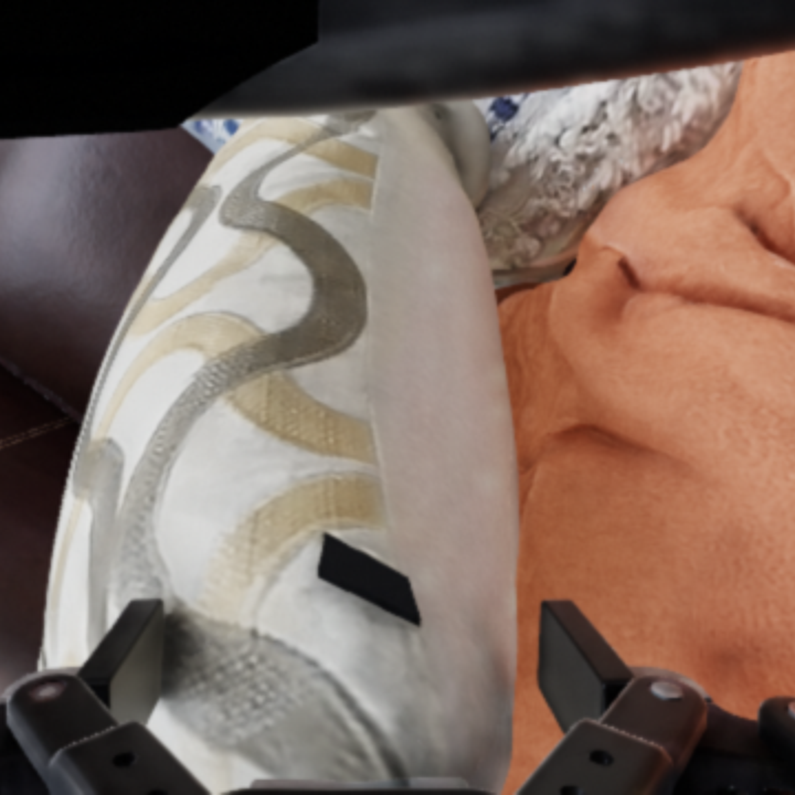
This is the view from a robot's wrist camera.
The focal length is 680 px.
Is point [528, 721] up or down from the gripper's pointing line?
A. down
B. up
A. down
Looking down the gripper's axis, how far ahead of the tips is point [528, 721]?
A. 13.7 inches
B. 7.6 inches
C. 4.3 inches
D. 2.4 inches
C. 4.3 inches
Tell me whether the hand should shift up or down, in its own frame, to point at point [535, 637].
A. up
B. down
B. down
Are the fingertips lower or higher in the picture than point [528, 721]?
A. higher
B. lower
A. higher
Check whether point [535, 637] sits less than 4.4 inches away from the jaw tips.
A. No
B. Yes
A. No
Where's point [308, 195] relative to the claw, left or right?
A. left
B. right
A. left
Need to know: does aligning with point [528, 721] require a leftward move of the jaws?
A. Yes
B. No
B. No
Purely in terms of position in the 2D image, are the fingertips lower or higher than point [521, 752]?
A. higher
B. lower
A. higher
